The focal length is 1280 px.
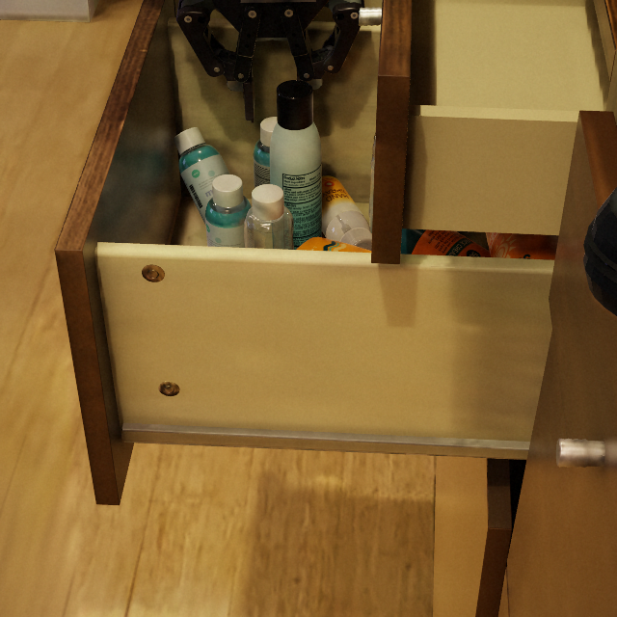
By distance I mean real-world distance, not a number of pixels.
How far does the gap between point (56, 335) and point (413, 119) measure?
1.50 meters

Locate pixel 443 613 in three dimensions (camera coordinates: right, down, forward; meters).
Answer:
(0.147, 0.331, 1.390)

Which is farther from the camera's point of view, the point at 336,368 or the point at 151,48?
the point at 151,48

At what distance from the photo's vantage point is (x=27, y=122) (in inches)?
102.71

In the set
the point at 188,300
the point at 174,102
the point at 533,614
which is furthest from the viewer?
the point at 174,102

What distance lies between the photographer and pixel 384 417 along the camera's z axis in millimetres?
845

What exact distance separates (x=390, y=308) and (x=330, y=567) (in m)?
1.03

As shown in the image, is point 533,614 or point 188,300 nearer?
point 533,614

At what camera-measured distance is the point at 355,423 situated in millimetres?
851

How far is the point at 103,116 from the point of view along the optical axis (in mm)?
845

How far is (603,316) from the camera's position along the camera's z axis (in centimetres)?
53.6

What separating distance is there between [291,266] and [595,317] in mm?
249

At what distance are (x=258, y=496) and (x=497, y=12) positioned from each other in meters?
1.06

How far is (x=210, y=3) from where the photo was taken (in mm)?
928

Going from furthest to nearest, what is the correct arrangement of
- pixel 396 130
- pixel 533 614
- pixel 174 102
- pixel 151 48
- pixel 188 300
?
1. pixel 174 102
2. pixel 151 48
3. pixel 188 300
4. pixel 533 614
5. pixel 396 130

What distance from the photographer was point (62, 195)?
7.929ft

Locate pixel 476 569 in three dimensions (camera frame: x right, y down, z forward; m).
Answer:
(0.125, 0.194, 0.952)

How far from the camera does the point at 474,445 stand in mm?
849

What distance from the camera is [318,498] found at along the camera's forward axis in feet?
6.06

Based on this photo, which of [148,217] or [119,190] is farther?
[148,217]

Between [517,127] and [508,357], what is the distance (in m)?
0.17

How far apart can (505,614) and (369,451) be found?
5.45 inches

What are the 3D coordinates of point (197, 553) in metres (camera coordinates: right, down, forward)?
(-0.154, 0.339, 1.771)
